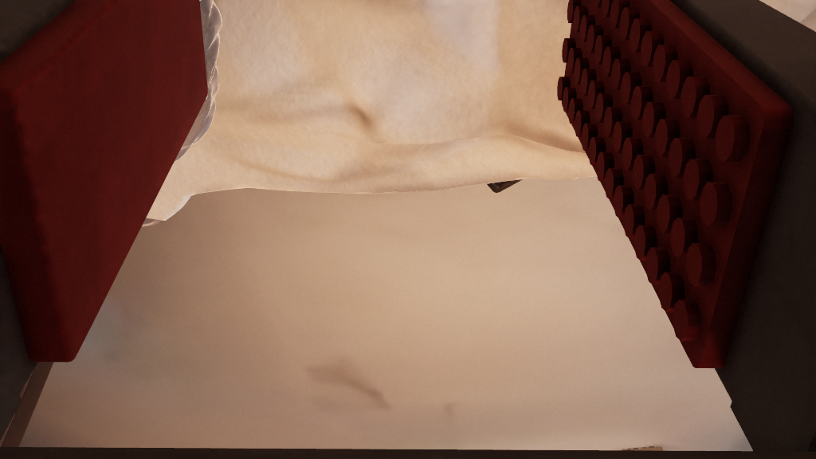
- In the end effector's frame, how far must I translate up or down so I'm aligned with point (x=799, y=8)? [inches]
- Down by 1.6 inches
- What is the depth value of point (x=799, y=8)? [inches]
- 10.3 inches
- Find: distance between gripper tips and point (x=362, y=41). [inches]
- 7.4 inches
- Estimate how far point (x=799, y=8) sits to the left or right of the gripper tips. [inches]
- Right by 5.2 inches
